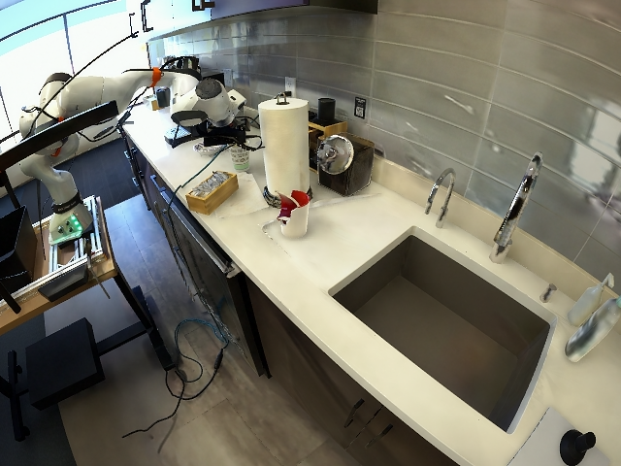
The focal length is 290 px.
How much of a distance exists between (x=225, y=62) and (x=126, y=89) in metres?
1.152

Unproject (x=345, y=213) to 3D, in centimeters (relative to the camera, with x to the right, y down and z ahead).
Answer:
(11.1, -6.2, 90.9)

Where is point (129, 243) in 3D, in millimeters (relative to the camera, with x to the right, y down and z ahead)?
(-1479, 83, 2067)

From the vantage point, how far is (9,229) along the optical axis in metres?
0.810

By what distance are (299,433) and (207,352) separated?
64.5cm

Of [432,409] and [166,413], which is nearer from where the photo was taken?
[432,409]

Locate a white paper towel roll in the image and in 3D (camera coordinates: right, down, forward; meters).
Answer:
(277, 136), at (-0.090, -0.269, 0.778)

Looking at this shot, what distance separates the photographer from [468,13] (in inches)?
20.98

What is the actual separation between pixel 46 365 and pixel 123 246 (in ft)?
3.977

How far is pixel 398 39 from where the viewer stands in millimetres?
730

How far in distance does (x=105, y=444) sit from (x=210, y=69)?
2.309 meters

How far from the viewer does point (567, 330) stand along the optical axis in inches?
20.87

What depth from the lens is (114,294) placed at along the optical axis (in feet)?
5.447

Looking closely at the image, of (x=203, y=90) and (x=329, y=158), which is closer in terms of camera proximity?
(x=203, y=90)

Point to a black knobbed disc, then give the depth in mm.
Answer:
[569, 436], 314 mm

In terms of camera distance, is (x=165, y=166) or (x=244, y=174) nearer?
(x=244, y=174)

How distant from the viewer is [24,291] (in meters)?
0.655

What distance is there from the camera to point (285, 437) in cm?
108.3

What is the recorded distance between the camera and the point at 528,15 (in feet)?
1.374
